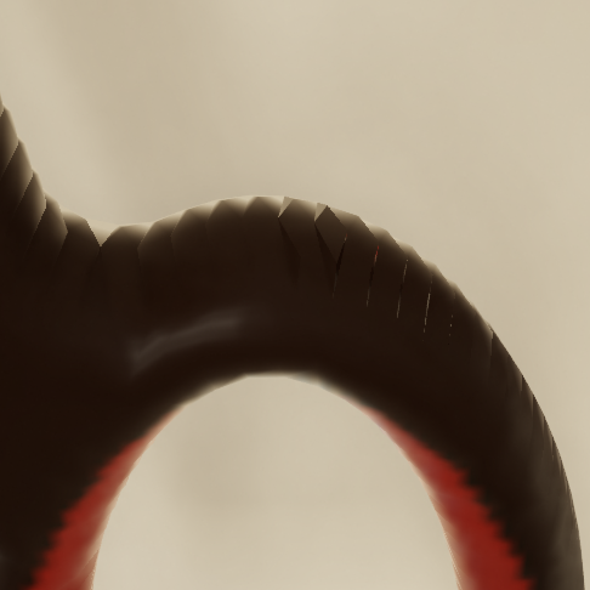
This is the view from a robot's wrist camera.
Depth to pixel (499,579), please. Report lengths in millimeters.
76 millimeters.
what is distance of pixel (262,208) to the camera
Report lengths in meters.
0.066 meters.
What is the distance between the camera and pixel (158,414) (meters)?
0.065 meters.
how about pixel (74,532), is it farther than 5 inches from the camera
Nope.
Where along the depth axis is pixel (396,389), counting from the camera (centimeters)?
6.5 centimeters.
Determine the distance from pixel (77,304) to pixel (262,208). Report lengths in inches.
0.4 inches.
